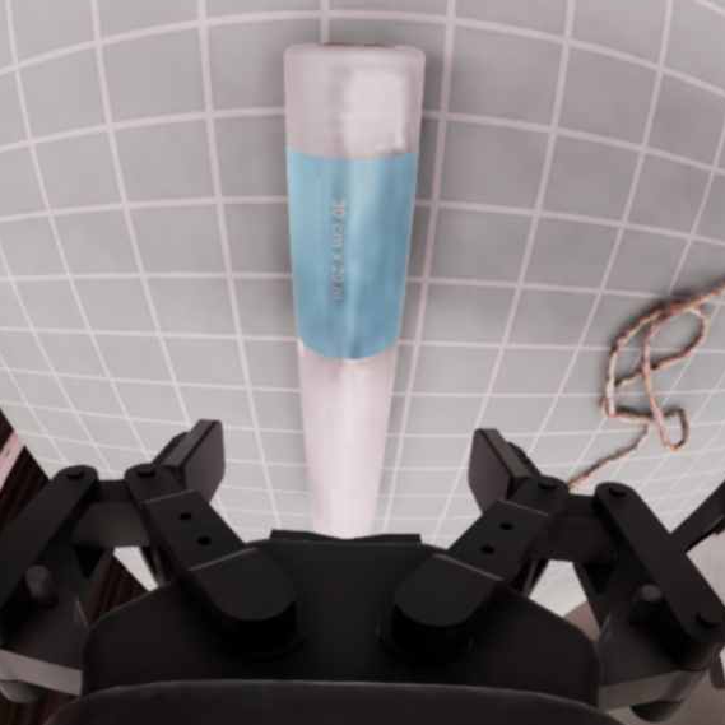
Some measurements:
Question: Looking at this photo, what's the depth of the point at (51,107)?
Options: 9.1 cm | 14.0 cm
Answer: 14.0 cm

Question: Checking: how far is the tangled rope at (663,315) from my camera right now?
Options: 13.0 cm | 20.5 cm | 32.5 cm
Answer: 20.5 cm

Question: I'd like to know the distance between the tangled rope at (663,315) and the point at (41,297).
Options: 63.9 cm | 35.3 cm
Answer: 35.3 cm

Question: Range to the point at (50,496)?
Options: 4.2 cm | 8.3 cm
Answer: 8.3 cm

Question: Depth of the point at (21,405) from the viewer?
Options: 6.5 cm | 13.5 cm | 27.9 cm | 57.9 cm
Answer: 27.9 cm

